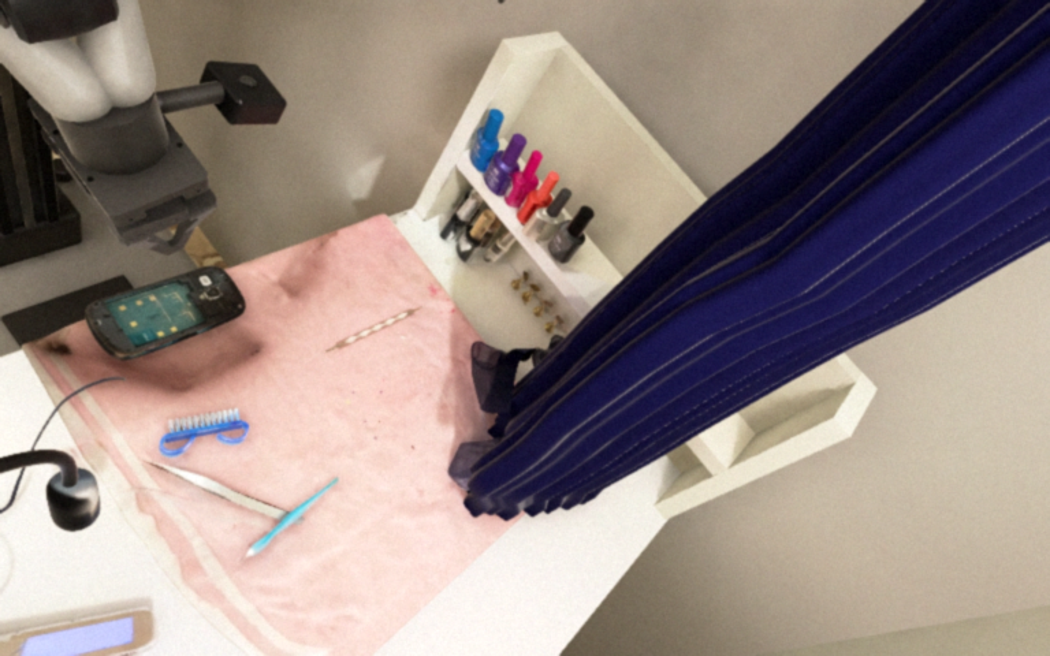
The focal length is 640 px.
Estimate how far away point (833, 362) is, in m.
0.593
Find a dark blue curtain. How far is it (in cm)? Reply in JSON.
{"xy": [736, 313], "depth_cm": 33.8}
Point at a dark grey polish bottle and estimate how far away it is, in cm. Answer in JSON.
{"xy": [562, 250], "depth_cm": 66.1}
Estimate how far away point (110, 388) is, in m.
0.521
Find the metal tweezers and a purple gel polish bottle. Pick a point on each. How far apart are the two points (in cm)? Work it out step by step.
Metal tweezers: at (260, 507), depth ≈ 52.2 cm
Purple gel polish bottle: at (498, 186), depth ≈ 67.5 cm
Gap across the image ≈ 35.3 cm
Depth gap = 67.5 - 52.2 = 15.3 cm
Distance = √(gap across the image² + depth gap²) = √(35.3² + 15.3²) = 38.5 cm
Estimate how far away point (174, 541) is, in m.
0.485
